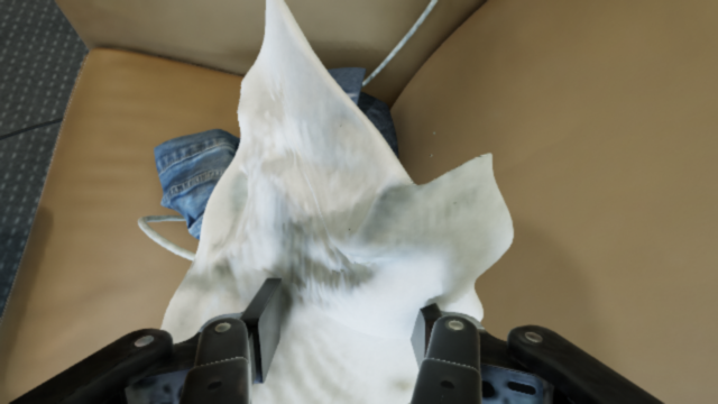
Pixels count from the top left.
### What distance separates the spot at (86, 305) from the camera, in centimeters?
Approx. 37.3 centimeters

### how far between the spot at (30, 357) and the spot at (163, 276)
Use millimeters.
Approx. 150 millimeters

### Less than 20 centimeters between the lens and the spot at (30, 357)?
Nope

